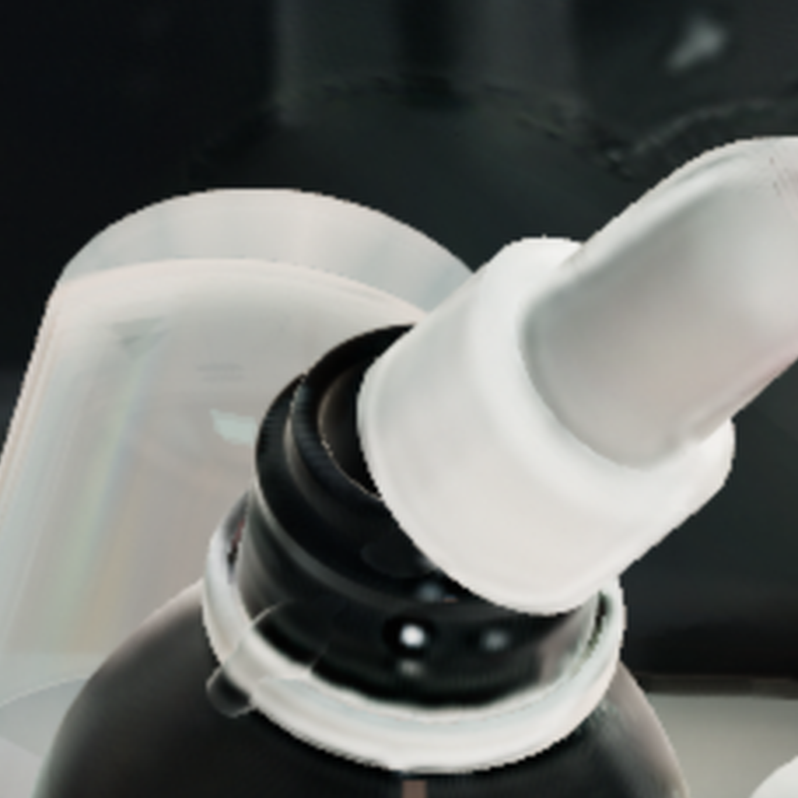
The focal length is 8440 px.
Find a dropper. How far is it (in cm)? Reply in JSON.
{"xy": [603, 421], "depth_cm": 56.3}
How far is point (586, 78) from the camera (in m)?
0.741
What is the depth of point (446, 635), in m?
0.585
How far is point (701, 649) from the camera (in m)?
0.710
